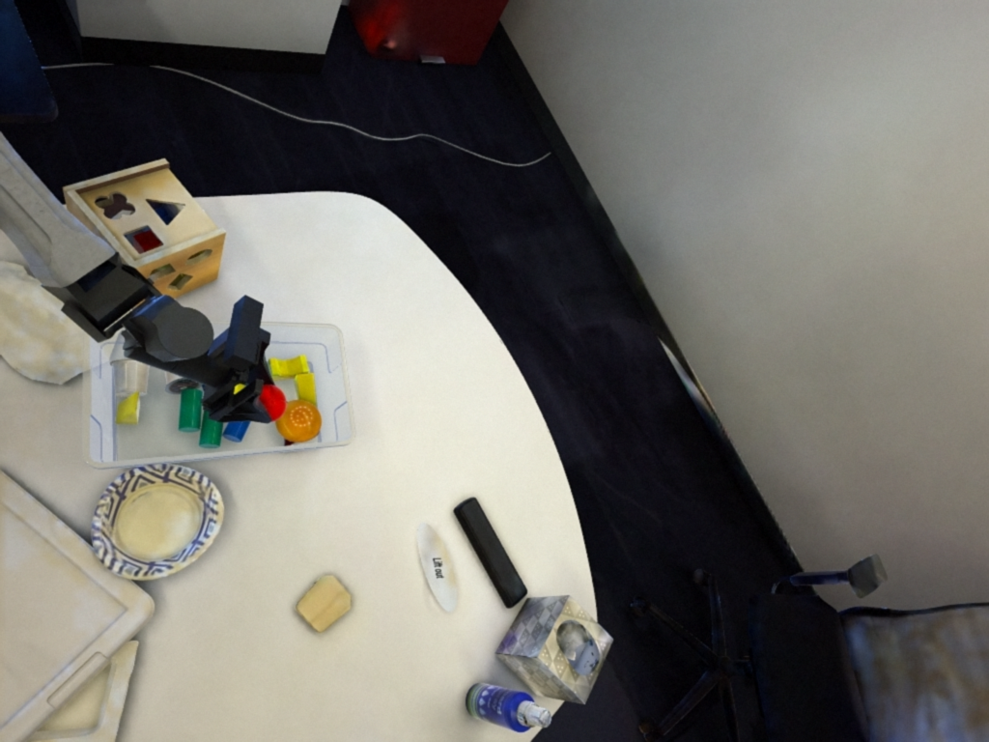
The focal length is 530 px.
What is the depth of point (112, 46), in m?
1.688
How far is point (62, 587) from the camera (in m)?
0.645
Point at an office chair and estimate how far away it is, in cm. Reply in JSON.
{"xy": [801, 672], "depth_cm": 156.8}
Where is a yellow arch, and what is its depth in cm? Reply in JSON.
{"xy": [275, 366], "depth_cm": 86.5}
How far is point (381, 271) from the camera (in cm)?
108.1
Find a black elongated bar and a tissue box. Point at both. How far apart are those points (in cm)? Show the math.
Black elongated bar: at (502, 563), depth ≈ 95.8 cm
Tissue box: at (540, 646), depth ≈ 82.5 cm
Difference across the image ≈ 9.9 cm
Depth difference = 95.8 − 82.5 = 13.3 cm
Straight-line distance = √(difference across the image² + depth difference²) = √(9.9² + 13.3²) = 16.6 cm
